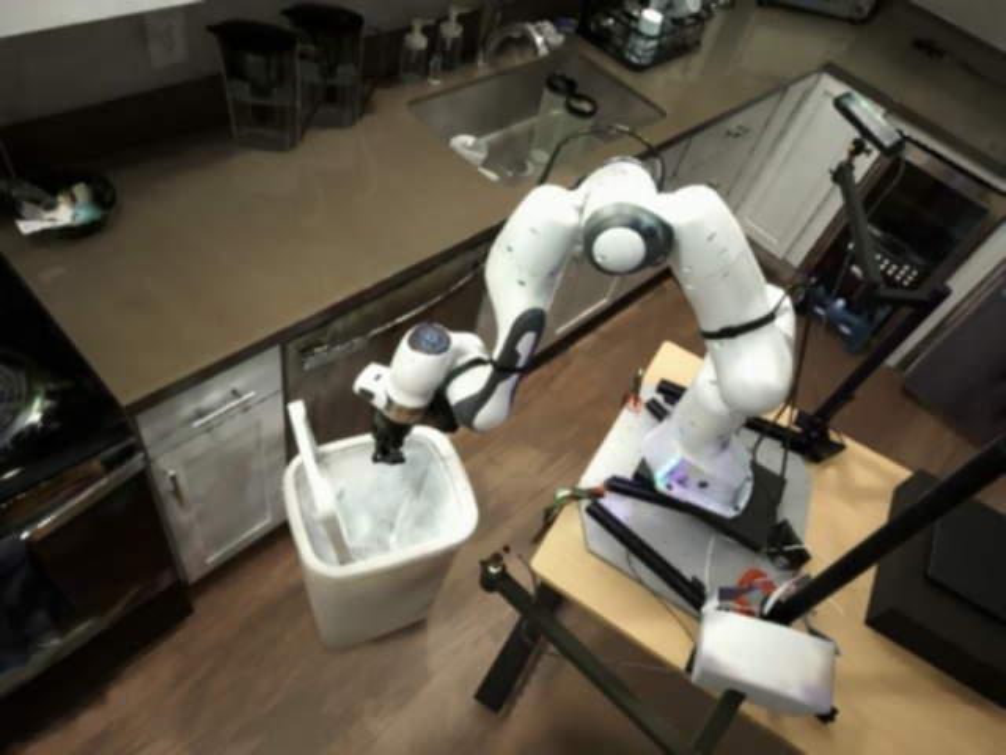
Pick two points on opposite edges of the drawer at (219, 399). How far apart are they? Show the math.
Physical span ≈ 29.2 cm
Opposite edges: (139, 440), (281, 369)
Apparent span = sqrt((281 - 139)^2 + (440 - 369)^2) = 159 px
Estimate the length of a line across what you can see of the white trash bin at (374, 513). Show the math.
Physical span ≈ 39.1 cm
Opposite edges: (292, 531), (469, 486)
Apparent span = sqrt((469 - 292)^2 + (531 - 486)^2) = 183 px
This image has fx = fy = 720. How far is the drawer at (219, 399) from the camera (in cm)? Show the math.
Depth = focal length * physical span / apparent span = 720 * 29.2 / 159 = 132.2 cm
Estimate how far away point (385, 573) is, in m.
1.526
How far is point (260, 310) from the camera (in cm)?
136.8
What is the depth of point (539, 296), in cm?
108.5
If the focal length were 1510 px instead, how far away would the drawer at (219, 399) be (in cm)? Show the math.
Depth = focal length * physical span / apparent span = 1510 * 29.2 / 159 = 277.3 cm
